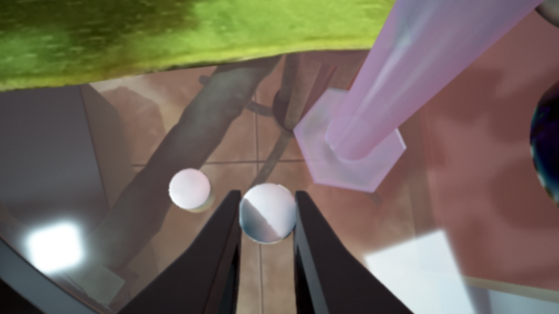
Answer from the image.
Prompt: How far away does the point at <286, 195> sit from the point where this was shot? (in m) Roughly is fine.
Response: Around 0.11 m

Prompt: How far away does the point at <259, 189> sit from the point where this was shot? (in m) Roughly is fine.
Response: Around 0.11 m

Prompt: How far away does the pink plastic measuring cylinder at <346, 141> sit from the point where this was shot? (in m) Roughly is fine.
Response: Around 0.15 m

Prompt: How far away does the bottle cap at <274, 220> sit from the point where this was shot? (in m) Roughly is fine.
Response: Around 0.11 m

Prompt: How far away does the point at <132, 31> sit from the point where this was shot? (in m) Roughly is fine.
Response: Around 0.19 m

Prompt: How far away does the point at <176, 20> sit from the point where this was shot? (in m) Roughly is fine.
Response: Around 0.19 m

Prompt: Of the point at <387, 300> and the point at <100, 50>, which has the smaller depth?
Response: The point at <387, 300>

